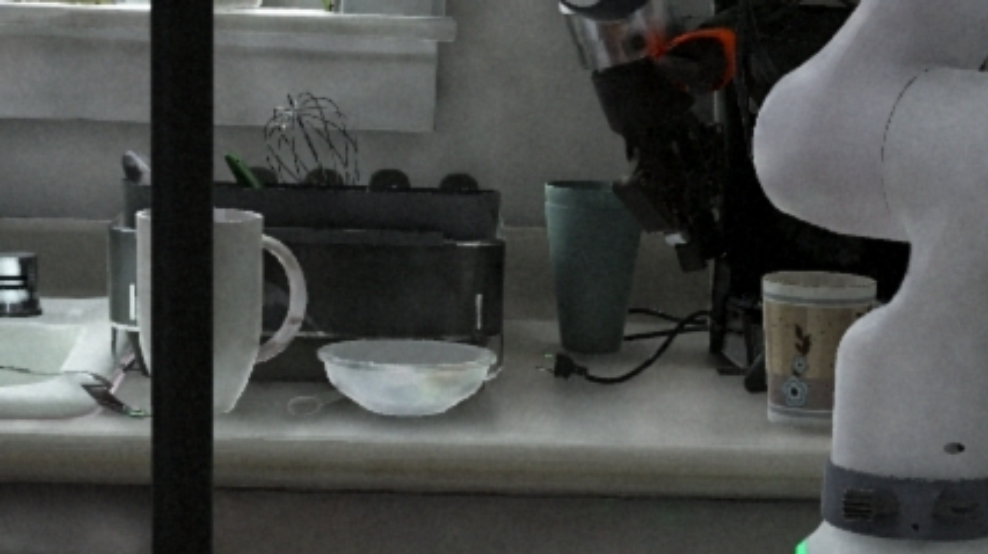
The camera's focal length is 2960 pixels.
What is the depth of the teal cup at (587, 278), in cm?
263.8
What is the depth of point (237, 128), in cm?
276.6
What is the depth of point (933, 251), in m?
1.774
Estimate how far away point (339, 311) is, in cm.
236.8
